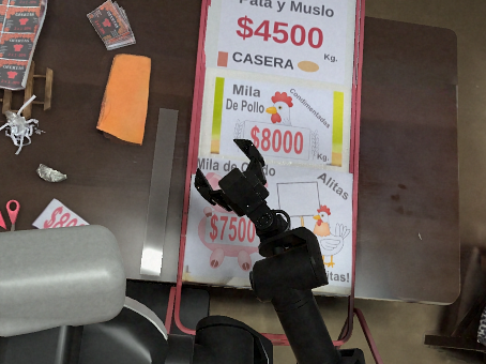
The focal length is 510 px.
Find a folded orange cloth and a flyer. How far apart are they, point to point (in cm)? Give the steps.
Folded orange cloth: at (123, 124), depth ≈ 127.2 cm
Flyer: at (112, 26), depth ≈ 131.9 cm
Difference in the image plane ≈ 27.0 cm
Depth difference = 131.9 - 127.2 = 4.7 cm
Distance = √(difference in the image plane² + depth difference²) = √(27.0² + 4.7²) = 27.4 cm
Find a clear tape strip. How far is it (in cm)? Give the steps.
Pixel: (147, 269)
Opposite edges: (149, 275), (169, 109)
Size in pixels = √((169 - 149)² + (275 - 109)²) = 167 px
True size ≈ 43.2 cm
Distance = focal length × true size / size in pixels = 510 × 43.2 / 167 = 131.9 cm
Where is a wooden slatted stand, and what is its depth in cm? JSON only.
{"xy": [28, 107], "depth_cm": 124.9}
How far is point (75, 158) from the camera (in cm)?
125.8
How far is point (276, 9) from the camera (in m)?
1.382
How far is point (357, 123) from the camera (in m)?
1.355
